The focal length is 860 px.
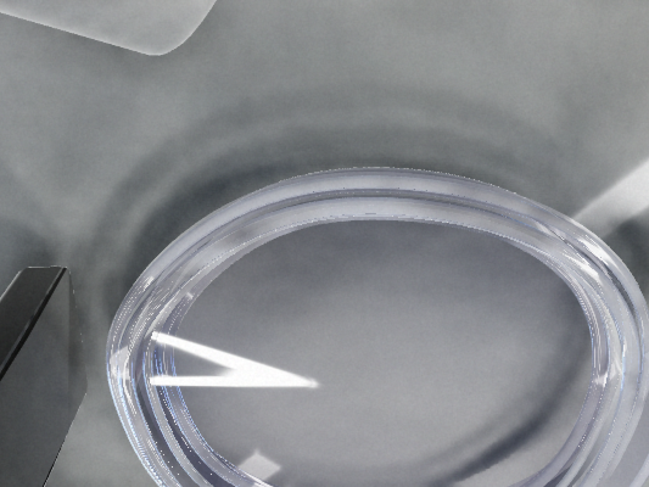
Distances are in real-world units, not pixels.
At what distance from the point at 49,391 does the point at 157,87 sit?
0.042m

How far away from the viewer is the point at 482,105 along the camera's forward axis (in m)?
0.112

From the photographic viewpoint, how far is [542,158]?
11.7cm

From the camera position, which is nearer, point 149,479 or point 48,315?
point 48,315

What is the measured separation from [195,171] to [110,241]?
1.8cm

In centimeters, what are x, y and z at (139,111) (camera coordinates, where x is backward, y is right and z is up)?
(-11.2, -2.4, 1.7)

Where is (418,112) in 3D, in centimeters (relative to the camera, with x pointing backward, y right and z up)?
(-11.3, 1.2, 1.7)

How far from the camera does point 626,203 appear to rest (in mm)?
122

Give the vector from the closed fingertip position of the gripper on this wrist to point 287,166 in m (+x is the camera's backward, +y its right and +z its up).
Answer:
(0.020, -0.012, 0.017)

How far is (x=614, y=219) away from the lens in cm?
12.3

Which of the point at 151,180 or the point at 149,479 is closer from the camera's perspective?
the point at 151,180

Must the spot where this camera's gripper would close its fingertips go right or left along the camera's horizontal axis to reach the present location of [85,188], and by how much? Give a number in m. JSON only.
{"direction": "left", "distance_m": 0.040}

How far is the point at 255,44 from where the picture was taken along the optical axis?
0.107m

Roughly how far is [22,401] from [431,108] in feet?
0.206

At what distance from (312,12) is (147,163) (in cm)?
3.1

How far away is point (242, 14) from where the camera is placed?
0.105 metres

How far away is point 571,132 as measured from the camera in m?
0.115

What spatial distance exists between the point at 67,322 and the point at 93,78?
0.112 ft

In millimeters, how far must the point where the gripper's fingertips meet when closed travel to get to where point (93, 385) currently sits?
48

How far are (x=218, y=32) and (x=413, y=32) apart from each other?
2.4 cm

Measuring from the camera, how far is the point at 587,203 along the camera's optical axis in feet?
0.399

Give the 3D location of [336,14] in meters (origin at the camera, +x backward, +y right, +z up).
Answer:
(-0.105, 0.001, 0.028)

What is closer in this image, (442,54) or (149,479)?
(442,54)

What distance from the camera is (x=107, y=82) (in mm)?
110

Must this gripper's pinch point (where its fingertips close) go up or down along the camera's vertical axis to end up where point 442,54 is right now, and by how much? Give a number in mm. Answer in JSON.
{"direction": "up", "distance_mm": 30}
